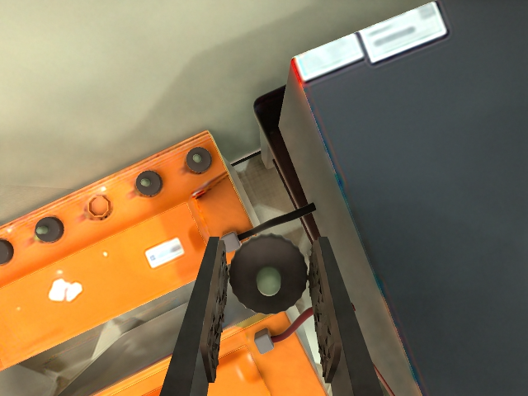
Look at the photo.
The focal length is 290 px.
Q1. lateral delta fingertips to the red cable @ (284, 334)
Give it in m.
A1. right 0.025 metres

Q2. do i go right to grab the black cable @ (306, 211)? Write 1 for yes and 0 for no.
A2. 1

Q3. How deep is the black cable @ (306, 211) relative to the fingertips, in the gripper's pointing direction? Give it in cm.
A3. about 14.5 centimetres

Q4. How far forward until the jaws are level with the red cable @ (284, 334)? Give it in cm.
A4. about 12.4 centimetres

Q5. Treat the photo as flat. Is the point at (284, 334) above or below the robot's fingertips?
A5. below

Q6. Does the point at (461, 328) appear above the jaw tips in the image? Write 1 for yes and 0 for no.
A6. 0

